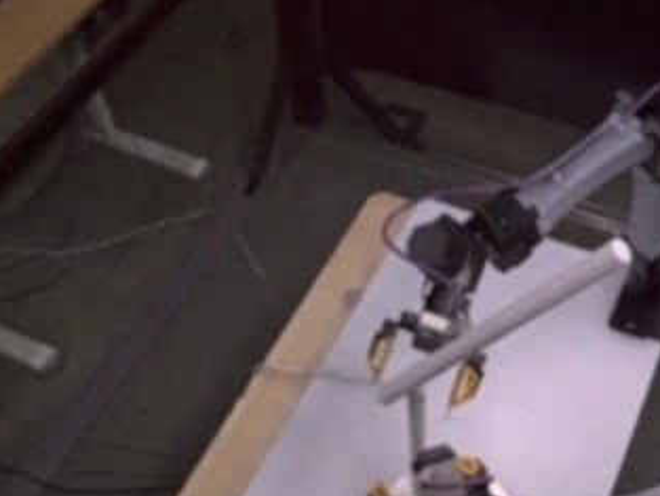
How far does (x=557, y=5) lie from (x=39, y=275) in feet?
4.966

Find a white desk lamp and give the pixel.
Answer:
(414, 380)

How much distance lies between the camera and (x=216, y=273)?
7.888 feet

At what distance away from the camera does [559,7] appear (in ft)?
6.745

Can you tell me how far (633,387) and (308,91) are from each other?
149.2cm

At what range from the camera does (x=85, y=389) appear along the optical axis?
218.5 cm

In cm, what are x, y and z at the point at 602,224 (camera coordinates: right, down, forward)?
(74.5, -6.3, 236.2)

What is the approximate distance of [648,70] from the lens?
2.070 metres

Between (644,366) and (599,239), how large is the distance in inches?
40.59

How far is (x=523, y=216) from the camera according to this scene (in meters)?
1.091

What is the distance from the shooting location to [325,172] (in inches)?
102.65

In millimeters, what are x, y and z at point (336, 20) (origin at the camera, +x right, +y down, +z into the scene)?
(24, -613, 2451)

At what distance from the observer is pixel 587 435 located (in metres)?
1.307

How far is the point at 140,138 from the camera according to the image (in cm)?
272.4

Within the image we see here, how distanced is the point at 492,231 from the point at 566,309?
16.66 inches
